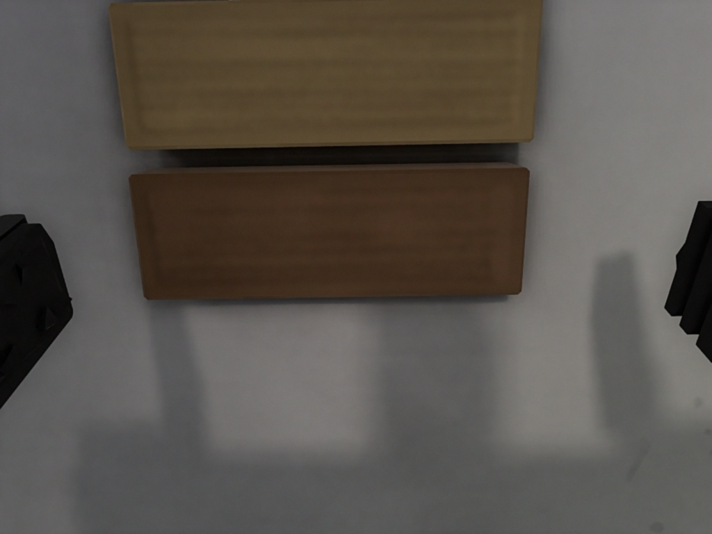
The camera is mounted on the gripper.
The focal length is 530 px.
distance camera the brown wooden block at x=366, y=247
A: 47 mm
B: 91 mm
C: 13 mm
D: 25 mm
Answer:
B
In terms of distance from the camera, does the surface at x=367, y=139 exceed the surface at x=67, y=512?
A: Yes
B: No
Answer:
B
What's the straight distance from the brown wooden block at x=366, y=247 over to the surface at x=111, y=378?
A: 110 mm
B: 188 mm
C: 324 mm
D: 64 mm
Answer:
D
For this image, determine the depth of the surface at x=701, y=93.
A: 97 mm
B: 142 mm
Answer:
A
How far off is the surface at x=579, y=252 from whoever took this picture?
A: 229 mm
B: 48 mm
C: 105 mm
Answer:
C
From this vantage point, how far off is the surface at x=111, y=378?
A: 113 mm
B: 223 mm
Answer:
A
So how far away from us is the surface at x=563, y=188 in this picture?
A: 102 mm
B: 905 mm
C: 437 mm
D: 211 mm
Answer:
A
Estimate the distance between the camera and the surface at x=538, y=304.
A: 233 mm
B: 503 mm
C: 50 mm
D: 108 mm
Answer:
D
